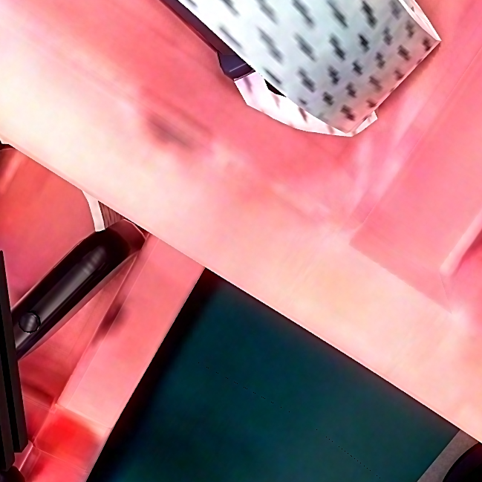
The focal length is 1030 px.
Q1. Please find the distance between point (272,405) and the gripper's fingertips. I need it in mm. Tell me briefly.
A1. 254 mm away.

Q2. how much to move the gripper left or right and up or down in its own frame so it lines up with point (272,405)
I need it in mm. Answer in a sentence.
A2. Move the gripper 35 mm to the left and 106 mm down.

